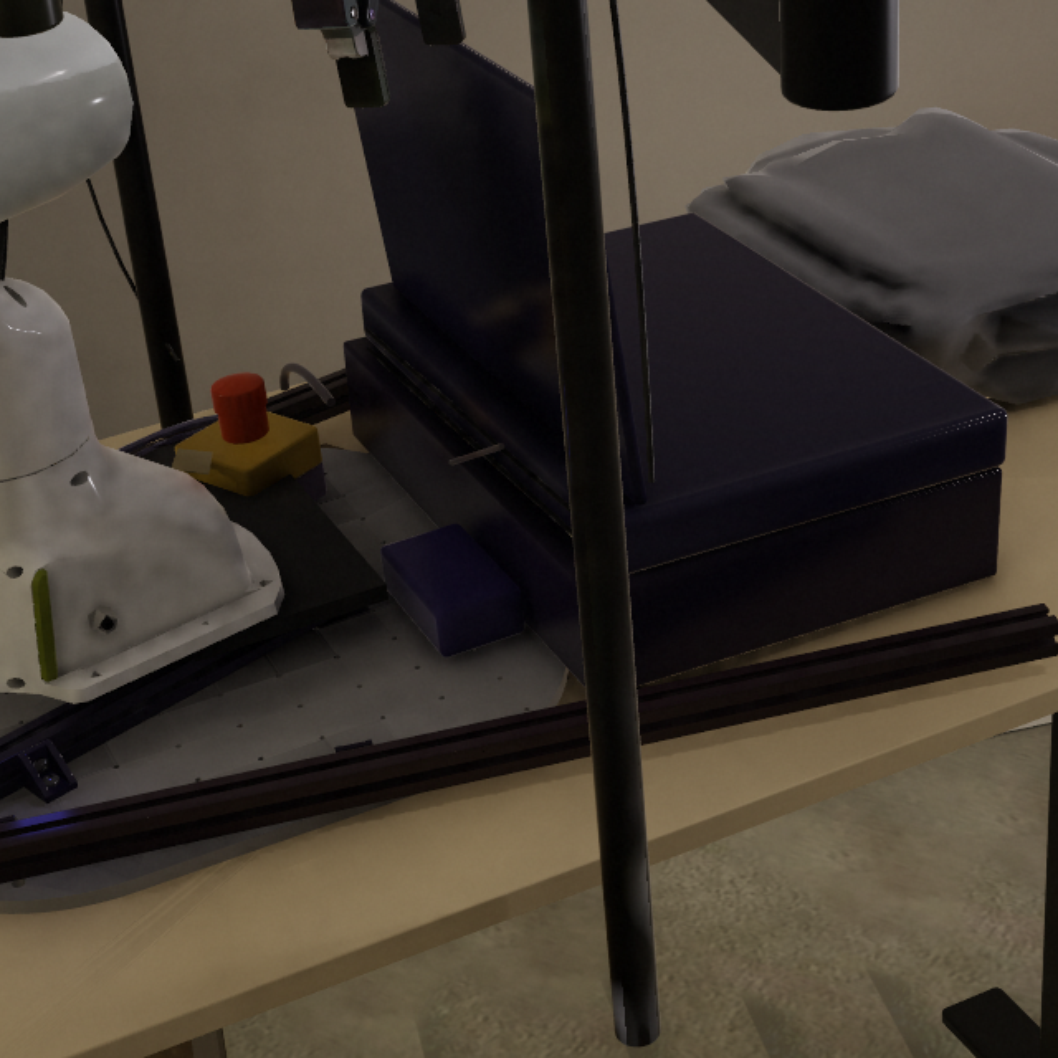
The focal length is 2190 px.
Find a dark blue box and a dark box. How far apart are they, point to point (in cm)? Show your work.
Dark blue box: pixel (480, 615), depth ~ 140.9 cm
Dark box: pixel (771, 597), depth ~ 138.0 cm
Gap across the image ~ 18.4 cm
Depth gap = 140.9 - 138.0 = 2.9 cm
Total distance = sqrt(gap across the image**2 + depth gap**2) = sqrt(18.4**2 + 2.9**2) = 18.6 cm
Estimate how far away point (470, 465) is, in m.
1.468
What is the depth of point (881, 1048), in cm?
245.2
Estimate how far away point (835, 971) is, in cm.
256.8
